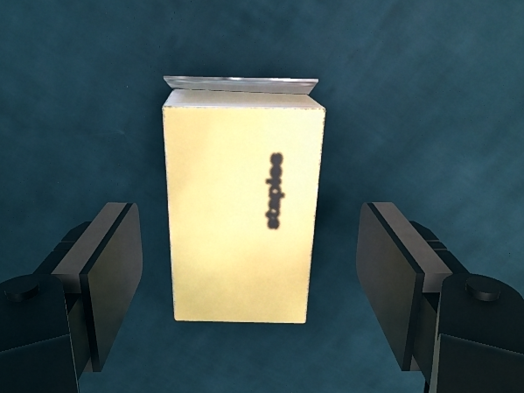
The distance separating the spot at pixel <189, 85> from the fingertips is 4 centimeters.
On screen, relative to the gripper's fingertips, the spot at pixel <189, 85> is higher.
